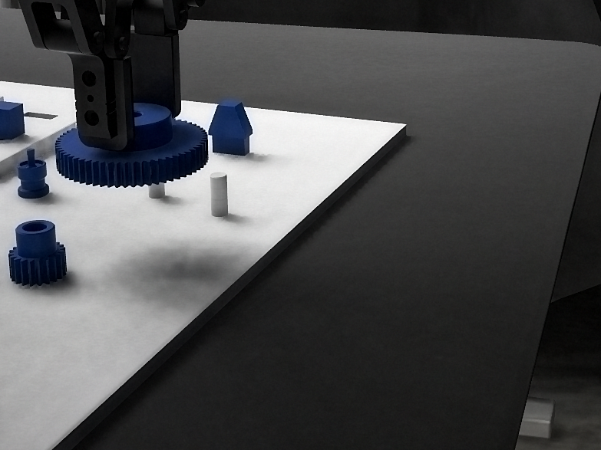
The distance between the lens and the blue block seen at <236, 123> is 67 centimetres.
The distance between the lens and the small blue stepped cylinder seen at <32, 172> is 61 centimetres.
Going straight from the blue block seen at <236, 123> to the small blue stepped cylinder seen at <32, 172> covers 11 centimetres.
